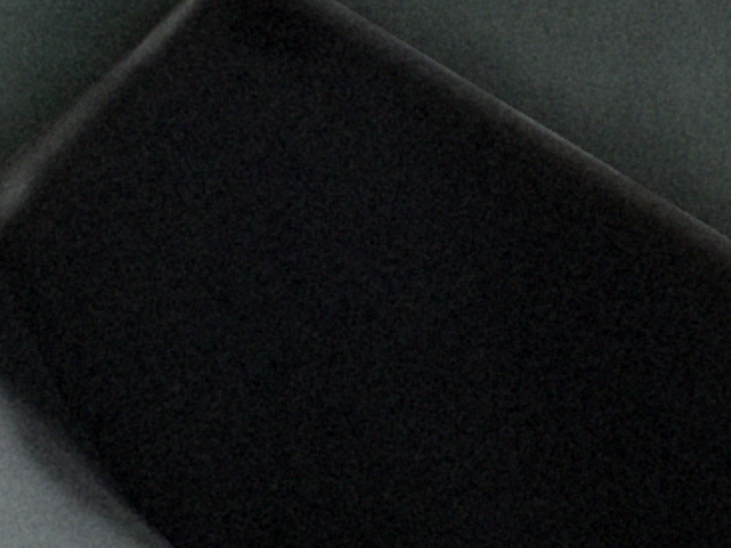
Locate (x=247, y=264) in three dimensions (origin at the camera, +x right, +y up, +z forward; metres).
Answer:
(-0.013, 0.001, 0.200)

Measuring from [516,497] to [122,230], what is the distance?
0.177 ft

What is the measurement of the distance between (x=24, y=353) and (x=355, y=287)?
0.126 feet

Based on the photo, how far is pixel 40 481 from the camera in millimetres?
178

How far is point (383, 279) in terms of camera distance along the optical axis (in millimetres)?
200

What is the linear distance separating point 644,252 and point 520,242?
0.047 feet

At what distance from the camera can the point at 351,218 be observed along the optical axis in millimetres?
203

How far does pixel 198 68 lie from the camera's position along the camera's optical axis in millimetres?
209

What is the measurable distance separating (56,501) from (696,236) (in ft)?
0.261

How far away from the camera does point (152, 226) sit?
0.201 meters

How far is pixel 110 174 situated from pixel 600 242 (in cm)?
5.7

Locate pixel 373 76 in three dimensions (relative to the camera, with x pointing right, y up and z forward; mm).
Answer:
(1, 23, 210)

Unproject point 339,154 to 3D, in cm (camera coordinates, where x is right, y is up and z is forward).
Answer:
(-0.3, 1.4, 20.6)

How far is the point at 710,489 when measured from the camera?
192mm

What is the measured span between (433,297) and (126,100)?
0.043 m

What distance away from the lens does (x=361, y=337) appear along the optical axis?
197 millimetres

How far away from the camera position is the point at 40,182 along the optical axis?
0.202 metres

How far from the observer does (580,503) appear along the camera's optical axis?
19.0cm
